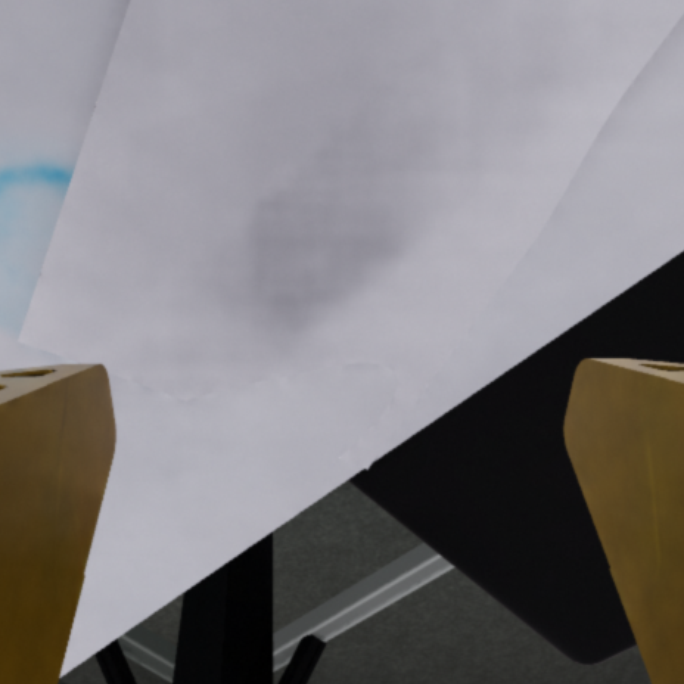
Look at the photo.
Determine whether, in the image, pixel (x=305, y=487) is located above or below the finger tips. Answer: Below.
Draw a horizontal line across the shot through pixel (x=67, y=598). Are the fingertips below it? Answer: No.
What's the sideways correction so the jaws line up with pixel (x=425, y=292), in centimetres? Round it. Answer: 3 cm right.
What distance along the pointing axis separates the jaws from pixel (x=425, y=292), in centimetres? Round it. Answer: ~7 cm.
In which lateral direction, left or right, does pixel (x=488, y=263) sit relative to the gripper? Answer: Right.
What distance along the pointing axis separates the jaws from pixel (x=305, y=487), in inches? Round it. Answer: ~3 in.
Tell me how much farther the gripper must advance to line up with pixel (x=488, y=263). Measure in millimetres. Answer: ~73 mm.
